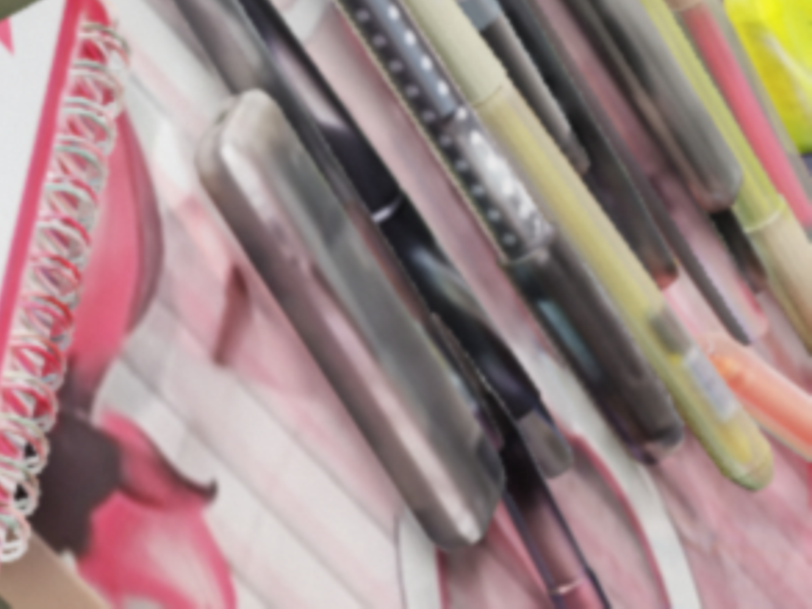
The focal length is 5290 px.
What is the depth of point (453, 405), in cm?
87.8
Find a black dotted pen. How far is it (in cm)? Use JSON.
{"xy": [461, 156], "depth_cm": 91.1}
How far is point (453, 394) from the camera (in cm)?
87.9
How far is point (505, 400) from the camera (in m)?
0.900
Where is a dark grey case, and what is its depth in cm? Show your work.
Pixel: (264, 167)
Edge pixels: (216, 109), (484, 530)
Size in pixels = sqrt((484 - 216)^2 + (530 - 109)^2) = 499 px
True size ≈ 8.6 cm
Depth = focal length * true size / size in pixels = 5290 * 8.6 / 499 = 91.2 cm
